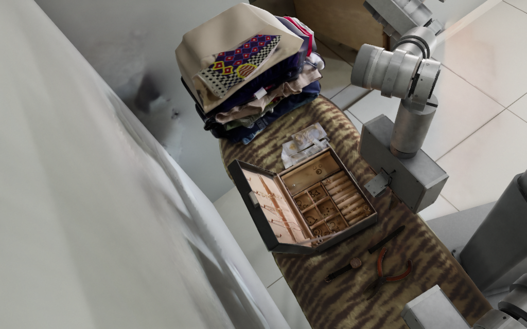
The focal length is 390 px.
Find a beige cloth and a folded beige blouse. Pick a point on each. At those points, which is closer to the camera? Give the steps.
Beige cloth: pixel (207, 66), depth ≈ 89.4 cm
Folded beige blouse: pixel (234, 113), depth ≈ 99.4 cm
Depths: 89.4 < 99.4
Answer: beige cloth
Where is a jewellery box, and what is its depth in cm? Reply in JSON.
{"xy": [271, 225], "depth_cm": 77.0}
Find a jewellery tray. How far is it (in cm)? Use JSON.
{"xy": [339, 196], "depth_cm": 88.2}
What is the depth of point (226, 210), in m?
1.927
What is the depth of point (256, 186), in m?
0.835
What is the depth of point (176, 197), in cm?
101.4
